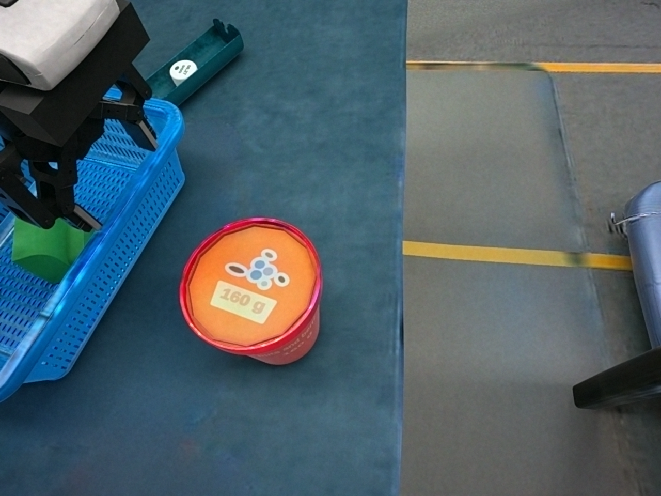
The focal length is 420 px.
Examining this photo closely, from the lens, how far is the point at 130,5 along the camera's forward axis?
0.241 m

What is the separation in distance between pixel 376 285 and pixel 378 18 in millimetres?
465

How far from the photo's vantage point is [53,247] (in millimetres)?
455

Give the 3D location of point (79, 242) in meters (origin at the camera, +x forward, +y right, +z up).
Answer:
(0.480, -0.289, 0.006)

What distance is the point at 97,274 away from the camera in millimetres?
428

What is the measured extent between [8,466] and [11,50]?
409mm

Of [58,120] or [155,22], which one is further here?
[155,22]

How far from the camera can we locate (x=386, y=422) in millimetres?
392

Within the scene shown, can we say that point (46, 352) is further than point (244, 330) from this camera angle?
Yes

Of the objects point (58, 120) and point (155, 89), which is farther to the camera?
point (155, 89)

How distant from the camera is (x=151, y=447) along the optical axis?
0.402 metres

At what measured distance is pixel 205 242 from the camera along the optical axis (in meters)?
0.355

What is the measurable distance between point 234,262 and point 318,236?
0.160 m

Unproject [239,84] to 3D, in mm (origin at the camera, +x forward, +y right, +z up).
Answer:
(630, -138, 246)

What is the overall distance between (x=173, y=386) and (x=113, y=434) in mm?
70

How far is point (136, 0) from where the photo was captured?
764 mm

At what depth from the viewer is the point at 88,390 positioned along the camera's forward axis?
0.434 meters
